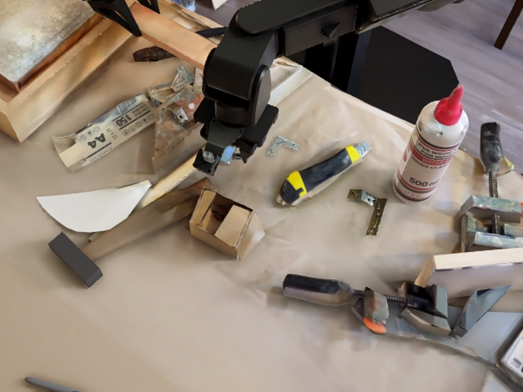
Query: which is nearer, the small brown cardboard box @ <238, 238> or the printed beige paper strip @ <135, 113>
Result: The small brown cardboard box
Query: Measure longest side of the small brown cardboard box @ <238, 238>. Use inches. A rough figure will do. Say it as you would aloud.
Result: Four inches
Query: Width across the small brown cardboard box @ <238, 238>, please. Use inches. A rough figure will do. Say it as you would aloud.
Result: Three inches
Query: What distance is there between the small brown cardboard box @ <238, 238> and the brown wooden handle @ <169, 203> in inches? A rough figure will do. Say it as you would aloud.
Result: Five inches
